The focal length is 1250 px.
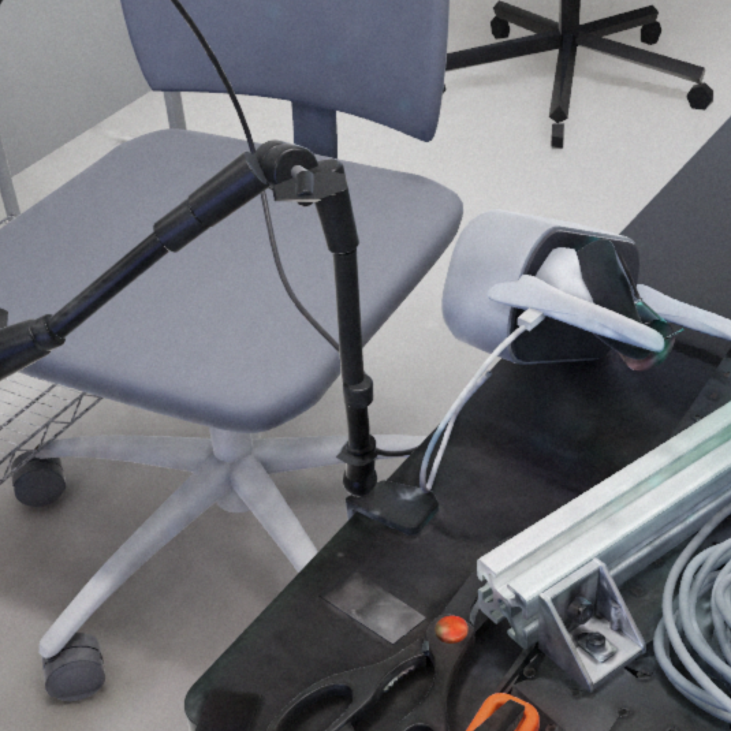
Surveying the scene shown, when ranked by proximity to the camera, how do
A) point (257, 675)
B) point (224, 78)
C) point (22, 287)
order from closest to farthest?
point (257, 675), point (224, 78), point (22, 287)

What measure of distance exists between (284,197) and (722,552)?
0.297 meters

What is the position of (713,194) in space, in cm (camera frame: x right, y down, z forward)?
(28.9, -14.2, 101.2)

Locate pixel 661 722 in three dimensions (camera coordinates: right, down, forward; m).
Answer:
(0.142, 0.171, 0.587)

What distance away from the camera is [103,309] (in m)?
1.330

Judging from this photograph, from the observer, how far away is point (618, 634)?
0.624 meters

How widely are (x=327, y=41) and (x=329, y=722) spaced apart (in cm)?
103.1

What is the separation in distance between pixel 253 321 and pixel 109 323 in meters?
0.148

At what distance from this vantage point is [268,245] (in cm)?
140.8

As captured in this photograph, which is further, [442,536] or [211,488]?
[211,488]

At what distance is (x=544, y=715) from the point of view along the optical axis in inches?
23.54

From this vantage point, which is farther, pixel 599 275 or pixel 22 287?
pixel 22 287

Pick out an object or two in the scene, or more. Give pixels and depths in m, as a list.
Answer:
- kitchen scissors [446, 640]: 0.638 m

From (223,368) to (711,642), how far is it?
2.313ft

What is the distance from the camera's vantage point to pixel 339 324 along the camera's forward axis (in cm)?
65.9

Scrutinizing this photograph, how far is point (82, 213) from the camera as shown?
1.493 metres

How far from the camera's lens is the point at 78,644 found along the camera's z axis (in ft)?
4.962

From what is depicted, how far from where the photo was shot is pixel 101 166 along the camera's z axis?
1.595 meters
